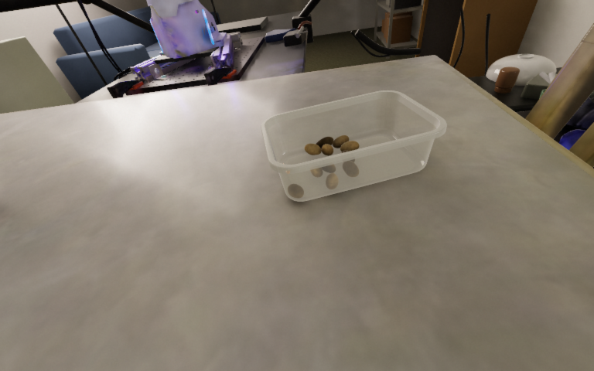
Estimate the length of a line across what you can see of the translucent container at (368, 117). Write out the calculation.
True size: about 15.2 cm
Edge pixels: (268, 162), (445, 121)
Size in the image = sqrt((445 - 268)^2 + (162 - 121)^2) = 182 px
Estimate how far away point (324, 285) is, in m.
0.169
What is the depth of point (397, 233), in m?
0.192
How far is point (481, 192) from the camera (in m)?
0.210
